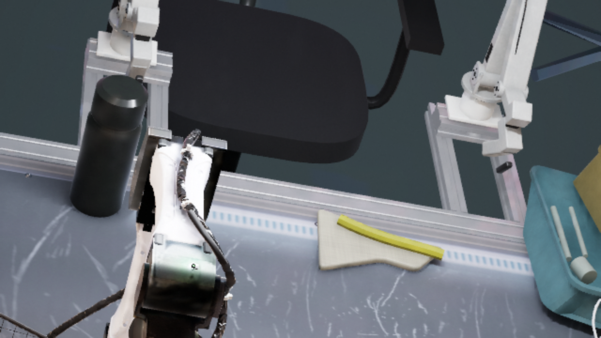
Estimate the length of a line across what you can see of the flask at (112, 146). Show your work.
Physical size ≈ 8.1 cm
Opposite edges: (81, 139), (136, 152)
Apparent size = √((136 - 81)² + (152 - 139)²) = 57 px
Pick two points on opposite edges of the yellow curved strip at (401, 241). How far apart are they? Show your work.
Physical size ≈ 17.0 cm
Opposite edges: (338, 220), (442, 256)
Apparent size = √((442 - 338)² + (256 - 220)²) = 110 px
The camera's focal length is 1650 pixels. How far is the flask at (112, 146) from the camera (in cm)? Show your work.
Depth = focal length · physical size / apparent size = 1650 · 8.1 / 57 = 234.5 cm
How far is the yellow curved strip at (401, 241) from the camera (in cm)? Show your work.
Depth = focal length · physical size / apparent size = 1650 · 17.0 / 110 = 255.0 cm
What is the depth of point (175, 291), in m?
1.67
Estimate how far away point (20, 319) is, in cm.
223.2
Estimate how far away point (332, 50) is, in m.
3.52
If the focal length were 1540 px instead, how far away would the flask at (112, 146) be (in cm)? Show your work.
Depth = focal length · physical size / apparent size = 1540 · 8.1 / 57 = 218.8 cm
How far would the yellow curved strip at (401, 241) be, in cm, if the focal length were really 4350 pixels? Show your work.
Depth = focal length · physical size / apparent size = 4350 · 17.0 / 110 = 672.3 cm
